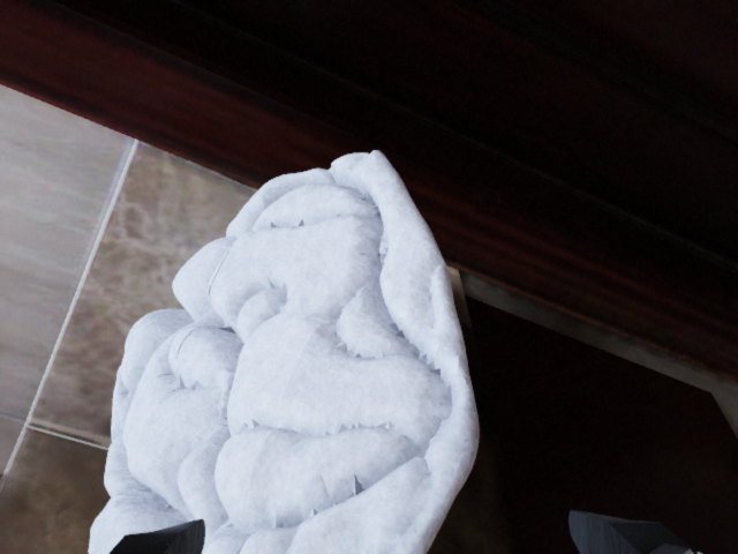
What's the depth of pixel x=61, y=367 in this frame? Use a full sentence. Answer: From the viewpoint of this photo, pixel x=61, y=367 is 0.777 metres away.
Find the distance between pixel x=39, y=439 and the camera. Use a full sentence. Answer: Measured from the camera, pixel x=39, y=439 is 0.824 metres away.
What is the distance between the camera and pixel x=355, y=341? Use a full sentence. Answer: In this image, the depth of pixel x=355, y=341 is roughly 0.376 metres.
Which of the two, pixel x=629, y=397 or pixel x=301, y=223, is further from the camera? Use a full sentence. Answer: Between pixel x=301, y=223 and pixel x=629, y=397, the one that lies farther from the camera is pixel x=629, y=397.
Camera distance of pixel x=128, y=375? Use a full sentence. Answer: From the viewpoint of this photo, pixel x=128, y=375 is 0.483 metres away.
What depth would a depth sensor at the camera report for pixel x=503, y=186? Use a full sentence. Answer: The distance between the lens and pixel x=503, y=186 is 0.717 metres.
